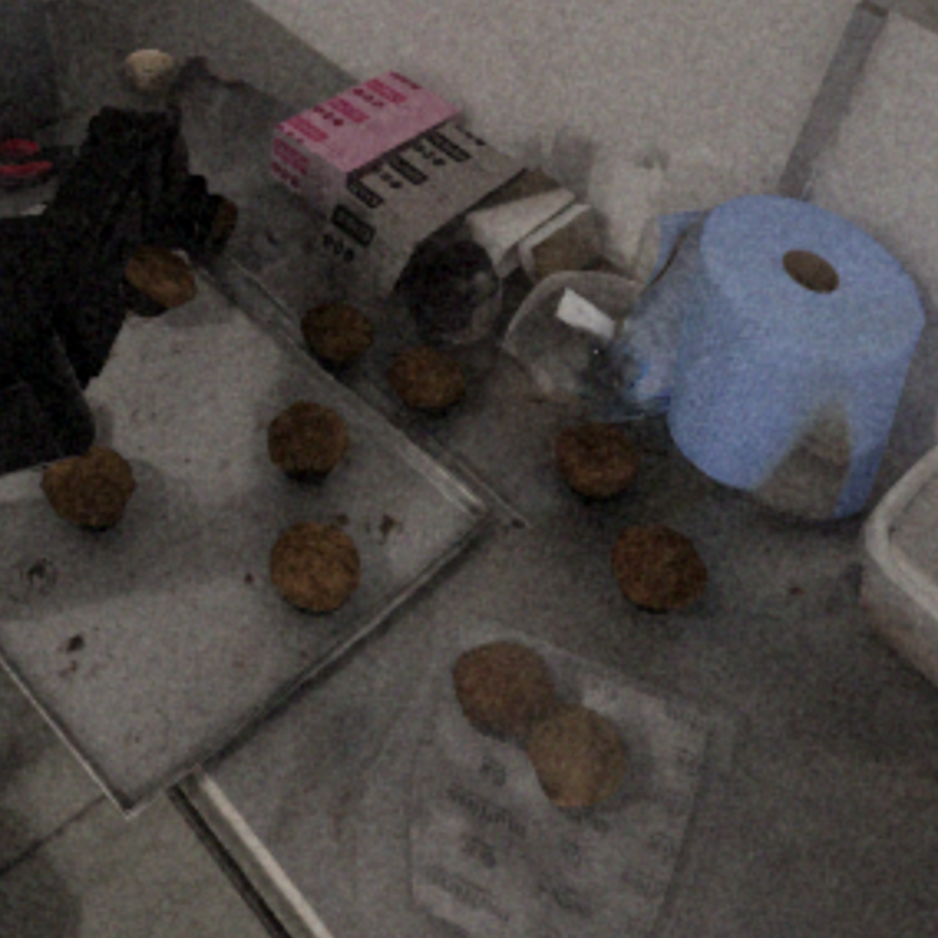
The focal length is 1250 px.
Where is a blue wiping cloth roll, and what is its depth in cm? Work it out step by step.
Location: (767, 384)
Opposite edges: (720, 488), (813, 204)
Size in pixels = sqrt((813 - 720)^2 + (488 - 204)^2) = 299 px
Physical size ≈ 27.0 cm
Depth = focal length * physical size / size in pixels = 1250 * 27.0 / 299 = 112.9 cm
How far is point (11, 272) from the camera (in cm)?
82.5
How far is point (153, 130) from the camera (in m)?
1.026
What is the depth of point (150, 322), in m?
1.275
